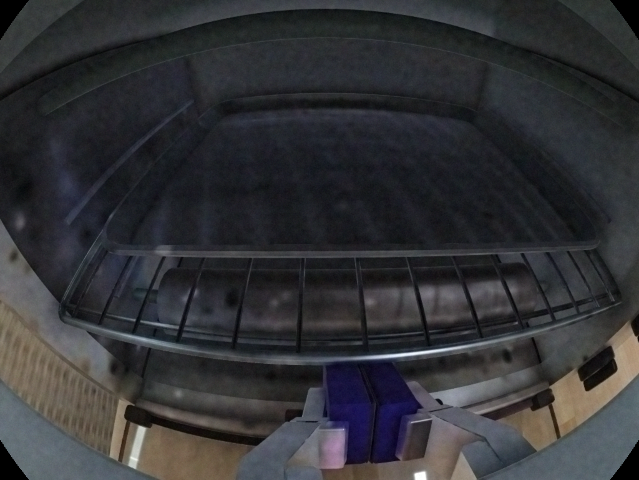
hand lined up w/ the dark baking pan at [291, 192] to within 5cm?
no
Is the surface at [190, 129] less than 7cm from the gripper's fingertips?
no
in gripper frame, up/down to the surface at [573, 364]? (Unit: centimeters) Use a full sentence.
The vertical component of the surface at [573, 364]'s offset from the gripper axis, in the wrist image, is 3.0cm down.
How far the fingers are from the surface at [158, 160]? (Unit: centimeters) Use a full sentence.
The surface at [158, 160] is located 15.0cm from the end effector's fingertips.
